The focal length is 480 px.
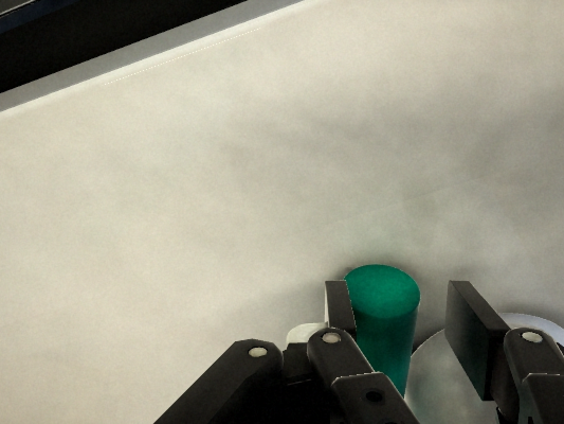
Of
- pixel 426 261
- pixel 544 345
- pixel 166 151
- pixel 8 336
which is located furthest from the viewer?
pixel 8 336

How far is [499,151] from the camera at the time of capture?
157 mm

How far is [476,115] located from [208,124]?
0.278ft

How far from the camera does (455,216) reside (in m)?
0.172

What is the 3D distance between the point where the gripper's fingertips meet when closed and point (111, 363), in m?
0.130

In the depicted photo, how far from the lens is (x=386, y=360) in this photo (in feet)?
0.562

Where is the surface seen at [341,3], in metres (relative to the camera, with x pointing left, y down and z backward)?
(-0.016, -0.058, -0.134)

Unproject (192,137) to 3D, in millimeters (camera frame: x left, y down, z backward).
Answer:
(29, -24, -156)

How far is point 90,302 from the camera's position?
197 mm

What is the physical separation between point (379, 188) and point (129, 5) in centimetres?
11.7

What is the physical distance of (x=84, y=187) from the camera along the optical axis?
16.7 cm

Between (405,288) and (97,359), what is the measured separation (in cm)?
13.9

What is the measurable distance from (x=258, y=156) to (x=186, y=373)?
0.116 meters

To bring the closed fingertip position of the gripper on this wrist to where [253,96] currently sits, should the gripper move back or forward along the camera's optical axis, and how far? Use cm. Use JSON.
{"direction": "back", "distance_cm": 1.9}

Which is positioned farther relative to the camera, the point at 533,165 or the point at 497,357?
the point at 533,165

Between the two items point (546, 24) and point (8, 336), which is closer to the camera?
point (546, 24)

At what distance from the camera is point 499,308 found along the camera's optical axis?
196 millimetres

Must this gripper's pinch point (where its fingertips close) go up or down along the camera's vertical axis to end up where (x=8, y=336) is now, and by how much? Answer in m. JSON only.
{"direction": "down", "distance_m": 0.021}

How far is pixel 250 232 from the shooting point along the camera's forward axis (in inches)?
6.96

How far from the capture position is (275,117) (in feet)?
0.499

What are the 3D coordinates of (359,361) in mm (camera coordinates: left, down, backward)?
(-18, 34, -110)

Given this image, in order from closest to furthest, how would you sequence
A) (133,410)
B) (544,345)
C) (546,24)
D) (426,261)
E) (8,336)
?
(544,345), (546,24), (426,261), (8,336), (133,410)

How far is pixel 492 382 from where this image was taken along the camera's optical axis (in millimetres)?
130

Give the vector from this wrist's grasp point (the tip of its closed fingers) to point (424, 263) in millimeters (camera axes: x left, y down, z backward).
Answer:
(-16, -13, -16)

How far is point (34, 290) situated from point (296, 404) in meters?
0.130

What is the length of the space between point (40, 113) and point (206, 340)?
111 millimetres

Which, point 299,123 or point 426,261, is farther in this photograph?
point 426,261
